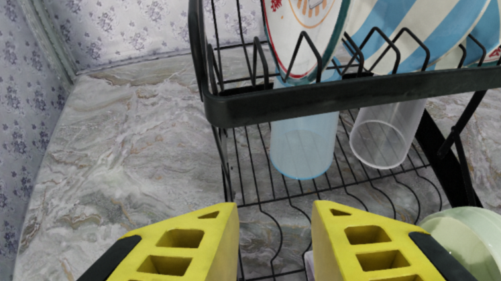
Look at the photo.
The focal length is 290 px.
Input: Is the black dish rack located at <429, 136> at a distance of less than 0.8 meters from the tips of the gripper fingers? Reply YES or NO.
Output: YES.
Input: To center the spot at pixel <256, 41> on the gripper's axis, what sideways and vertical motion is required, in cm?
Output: Left: 0.9 centimeters, up: 4.2 centimeters.
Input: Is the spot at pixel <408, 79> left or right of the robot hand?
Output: Right.
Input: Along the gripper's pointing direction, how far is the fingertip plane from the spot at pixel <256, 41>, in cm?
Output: Approx. 6.8 centimeters.
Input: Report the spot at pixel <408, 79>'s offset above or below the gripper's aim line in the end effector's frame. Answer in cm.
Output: Up: 2.8 centimeters.
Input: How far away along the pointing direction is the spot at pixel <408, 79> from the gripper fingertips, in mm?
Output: Approx. 60 millimeters.
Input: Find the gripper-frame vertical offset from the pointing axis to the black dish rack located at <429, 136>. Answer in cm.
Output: Down: 11.0 centimeters.
